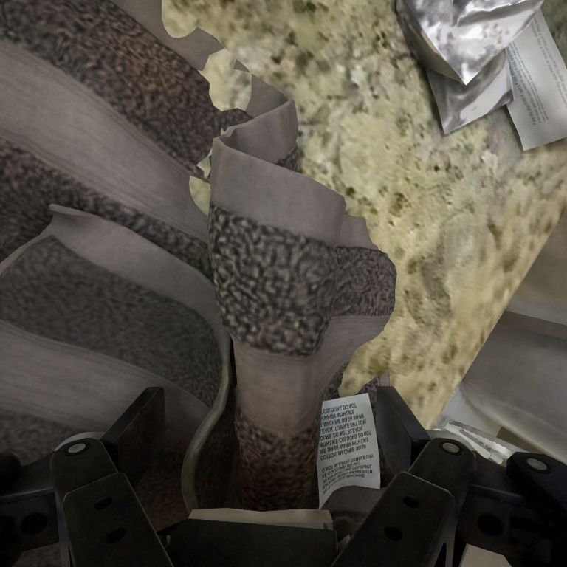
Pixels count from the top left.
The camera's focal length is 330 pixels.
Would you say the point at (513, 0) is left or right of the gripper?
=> Right
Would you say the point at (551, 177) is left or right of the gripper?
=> Right
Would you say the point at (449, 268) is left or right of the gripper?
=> Right
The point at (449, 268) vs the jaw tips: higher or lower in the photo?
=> Higher
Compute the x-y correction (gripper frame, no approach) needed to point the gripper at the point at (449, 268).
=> Right 11.4 cm and up 4.9 cm
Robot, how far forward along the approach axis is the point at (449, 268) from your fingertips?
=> About 7.7 cm
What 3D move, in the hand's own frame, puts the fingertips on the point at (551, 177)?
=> Right 19.6 cm, up 11.1 cm and forward 10.4 cm
